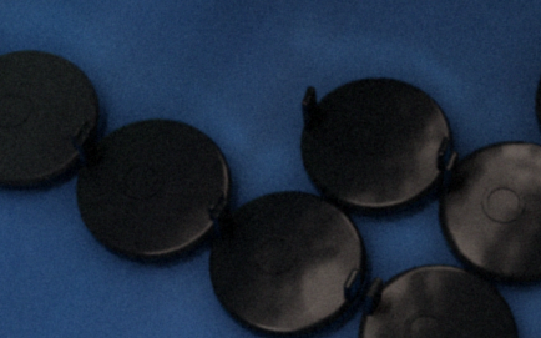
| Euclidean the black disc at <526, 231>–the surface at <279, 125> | 4cm. |
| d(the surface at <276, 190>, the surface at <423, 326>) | 3cm. |
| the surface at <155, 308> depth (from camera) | 27cm. |
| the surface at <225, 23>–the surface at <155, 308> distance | 5cm. |
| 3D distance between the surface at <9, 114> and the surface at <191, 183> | 3cm. |
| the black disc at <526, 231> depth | 27cm. |
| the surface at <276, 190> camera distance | 28cm. |
